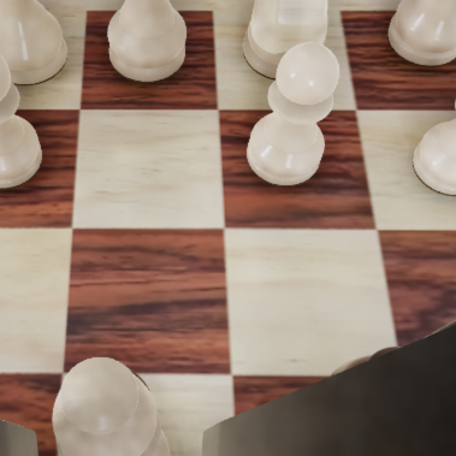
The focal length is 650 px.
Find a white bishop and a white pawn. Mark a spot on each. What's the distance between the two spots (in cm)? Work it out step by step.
White bishop: at (132, 31), depth ≈ 13.7 cm
White pawn: at (126, 444), depth ≈ 7.4 cm
Gap across the image ≈ 7.2 cm
Depth gap = 13.7 − 7.4 = 6.3 cm
Straight-line distance = √(gap across the image² + depth gap²) = √(7.2² + 6.3²) = 9.6 cm
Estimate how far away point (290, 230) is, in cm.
13.0
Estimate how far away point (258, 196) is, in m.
0.133
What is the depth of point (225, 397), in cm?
11.5
